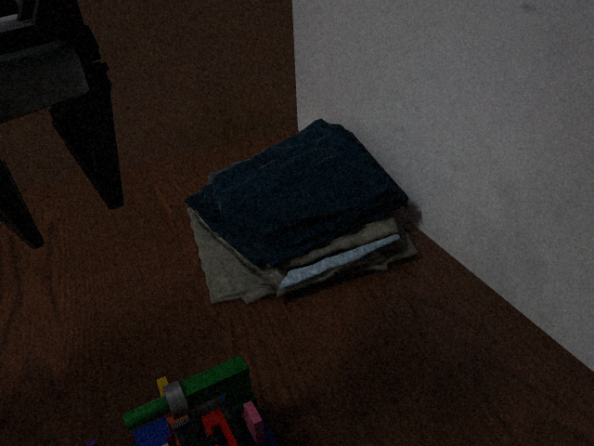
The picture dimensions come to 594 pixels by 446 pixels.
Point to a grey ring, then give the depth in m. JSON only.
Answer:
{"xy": [176, 390], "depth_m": 0.417}

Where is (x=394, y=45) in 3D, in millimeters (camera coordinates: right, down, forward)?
(146, -263, 728)

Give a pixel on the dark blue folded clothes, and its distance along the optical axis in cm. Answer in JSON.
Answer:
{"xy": [251, 200], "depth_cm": 73.7}

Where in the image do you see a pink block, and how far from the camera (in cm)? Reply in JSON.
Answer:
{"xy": [251, 420], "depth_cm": 43.2}

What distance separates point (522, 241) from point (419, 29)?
1.027 ft

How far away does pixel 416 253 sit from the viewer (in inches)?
28.29

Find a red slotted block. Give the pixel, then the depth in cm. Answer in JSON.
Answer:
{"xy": [218, 416], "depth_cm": 42.7}

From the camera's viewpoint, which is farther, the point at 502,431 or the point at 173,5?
the point at 173,5

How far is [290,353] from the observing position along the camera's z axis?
58.4 cm

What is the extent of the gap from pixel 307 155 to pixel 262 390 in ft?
1.291

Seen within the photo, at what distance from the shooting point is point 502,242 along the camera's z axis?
623mm

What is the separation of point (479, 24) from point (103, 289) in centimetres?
60.1

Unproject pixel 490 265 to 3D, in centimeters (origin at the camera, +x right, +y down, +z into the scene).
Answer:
(26.0, 5.7, 65.6)

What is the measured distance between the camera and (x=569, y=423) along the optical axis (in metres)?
0.491

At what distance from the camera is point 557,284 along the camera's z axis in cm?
55.8

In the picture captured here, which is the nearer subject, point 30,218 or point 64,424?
point 30,218

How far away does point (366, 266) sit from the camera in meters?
0.702

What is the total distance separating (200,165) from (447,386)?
0.685 meters

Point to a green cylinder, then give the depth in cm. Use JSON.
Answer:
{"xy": [142, 417], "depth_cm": 40.9}

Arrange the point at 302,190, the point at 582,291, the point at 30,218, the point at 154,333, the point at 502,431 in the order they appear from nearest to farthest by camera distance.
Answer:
the point at 30,218 → the point at 502,431 → the point at 582,291 → the point at 154,333 → the point at 302,190

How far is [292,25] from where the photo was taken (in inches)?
41.05

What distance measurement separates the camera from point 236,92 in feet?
3.488
